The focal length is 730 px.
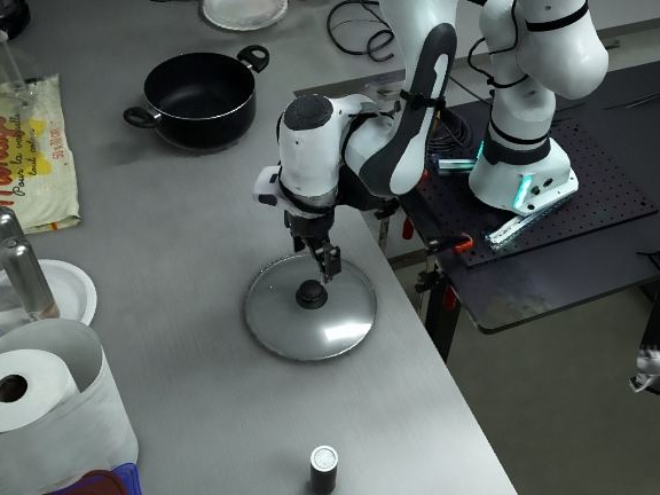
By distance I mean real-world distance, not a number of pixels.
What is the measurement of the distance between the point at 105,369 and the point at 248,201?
641mm

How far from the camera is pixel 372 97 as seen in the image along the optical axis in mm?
1940

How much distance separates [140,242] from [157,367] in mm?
296

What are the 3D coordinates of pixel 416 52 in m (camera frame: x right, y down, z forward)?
(0.114, -0.257, 0.957)

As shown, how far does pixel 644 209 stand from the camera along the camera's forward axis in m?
1.489

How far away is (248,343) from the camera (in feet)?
4.336

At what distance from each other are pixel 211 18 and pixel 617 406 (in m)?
1.679

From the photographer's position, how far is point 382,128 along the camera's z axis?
104.2cm

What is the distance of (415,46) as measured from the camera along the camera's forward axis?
37.61 inches

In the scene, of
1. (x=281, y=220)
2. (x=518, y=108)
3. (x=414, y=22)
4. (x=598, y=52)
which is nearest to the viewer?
(x=414, y=22)

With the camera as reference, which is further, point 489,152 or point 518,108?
point 489,152

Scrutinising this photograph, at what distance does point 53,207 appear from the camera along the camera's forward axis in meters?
1.516

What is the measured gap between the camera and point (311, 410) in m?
1.236

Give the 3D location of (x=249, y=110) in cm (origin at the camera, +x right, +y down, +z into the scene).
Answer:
(-17.8, -30.2, 162.5)

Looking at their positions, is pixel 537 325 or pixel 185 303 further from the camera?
pixel 537 325

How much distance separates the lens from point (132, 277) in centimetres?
141.3

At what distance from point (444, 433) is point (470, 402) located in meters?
1.104

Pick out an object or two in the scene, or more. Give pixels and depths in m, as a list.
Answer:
- glass pot lid [296,314]: 1.327 m
- black cooking pot [203,83]: 1.771 m
